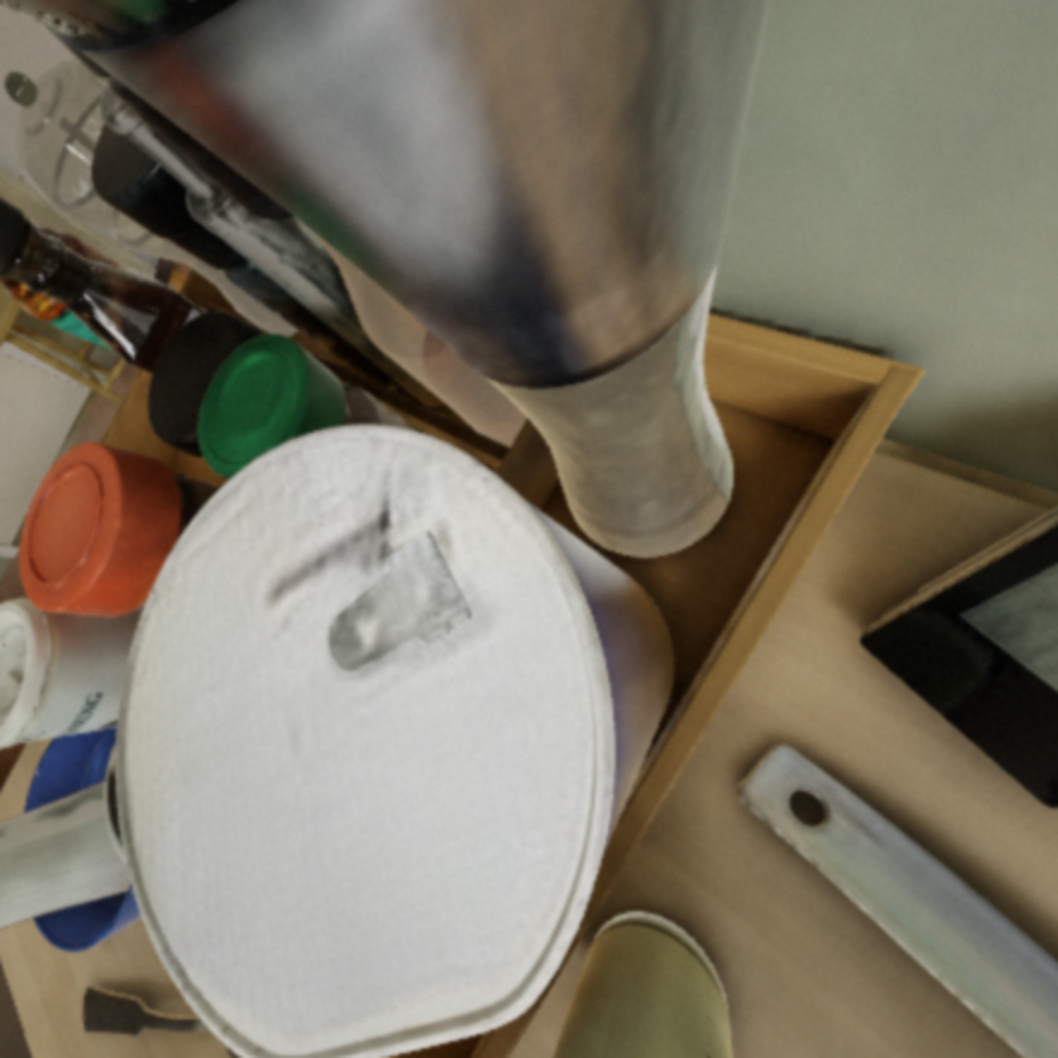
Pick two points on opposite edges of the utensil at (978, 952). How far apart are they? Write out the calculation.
Real size ≈ 2.5 cm
Edge pixels: (947, 988), (1009, 918)
Apparent size = sqrt((1009 - 947)^2 + (988 - 918)^2) = 94 px
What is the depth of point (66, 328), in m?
0.221
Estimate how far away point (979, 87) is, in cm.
7.5
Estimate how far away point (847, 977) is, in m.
0.145
